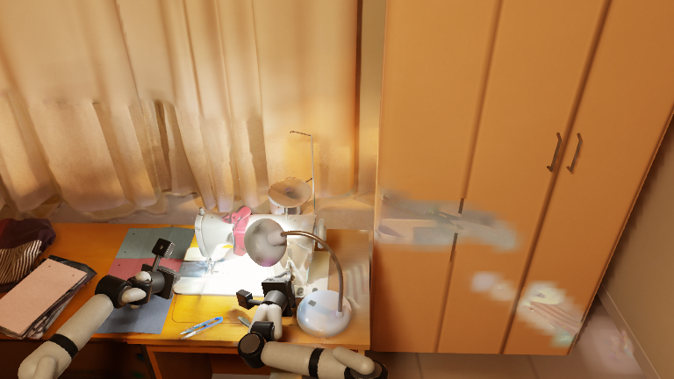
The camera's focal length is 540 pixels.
**The light pink fabric swatch at pixel (30,301) is how far from the camera?
A. 0.5 m
B. 1.4 m
C. 0.9 m
D. 0.3 m**
B.

**Find the distance between the blue thread snips at pixel (196,326) and the camera.
A. 2.1 m
B. 1.4 m**
B.

**distance from camera to the round shallow dish at pixel (288,190)?
A. 1.4 m
B. 2.9 m
C. 6.0 m
D. 12.3 m**
A.

